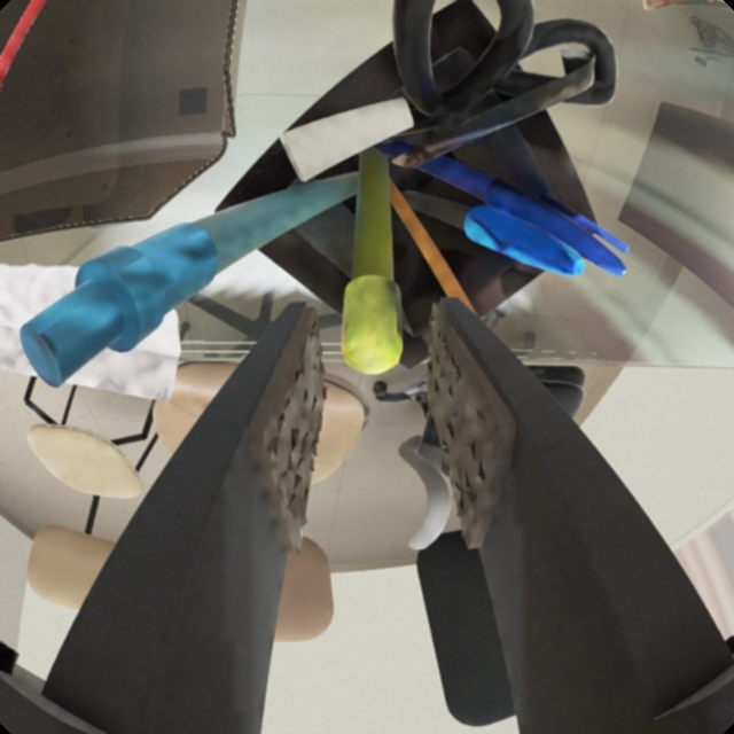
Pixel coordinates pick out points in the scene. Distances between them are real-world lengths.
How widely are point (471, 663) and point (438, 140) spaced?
90.5cm

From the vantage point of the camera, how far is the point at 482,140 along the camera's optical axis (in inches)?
3.85

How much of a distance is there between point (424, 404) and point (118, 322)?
3.001 ft

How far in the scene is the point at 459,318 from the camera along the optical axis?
0.209ft

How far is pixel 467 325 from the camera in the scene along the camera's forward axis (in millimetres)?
60

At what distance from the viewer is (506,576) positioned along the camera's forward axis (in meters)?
0.04

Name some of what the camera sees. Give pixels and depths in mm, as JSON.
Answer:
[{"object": "blue pen", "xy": [459, 176], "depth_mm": 96}, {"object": "yellow-green marker", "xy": [369, 223], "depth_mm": 94}, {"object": "black scissors", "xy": [592, 88], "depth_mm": 51}]

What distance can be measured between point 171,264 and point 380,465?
1803 millimetres

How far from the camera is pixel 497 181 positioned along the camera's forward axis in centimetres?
8.8

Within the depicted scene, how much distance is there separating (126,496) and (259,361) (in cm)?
119.9

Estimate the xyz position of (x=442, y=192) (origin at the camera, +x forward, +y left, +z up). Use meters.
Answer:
(0.145, -0.034, 0.080)

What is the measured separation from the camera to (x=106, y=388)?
0.617 ft

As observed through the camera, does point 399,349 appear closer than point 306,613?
Yes

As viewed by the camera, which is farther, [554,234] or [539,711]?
[554,234]

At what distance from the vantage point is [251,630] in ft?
0.10

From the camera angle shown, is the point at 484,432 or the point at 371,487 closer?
the point at 484,432

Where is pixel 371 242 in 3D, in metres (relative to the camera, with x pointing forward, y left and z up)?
(0.090, -0.001, 0.033)

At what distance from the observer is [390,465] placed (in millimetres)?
1775
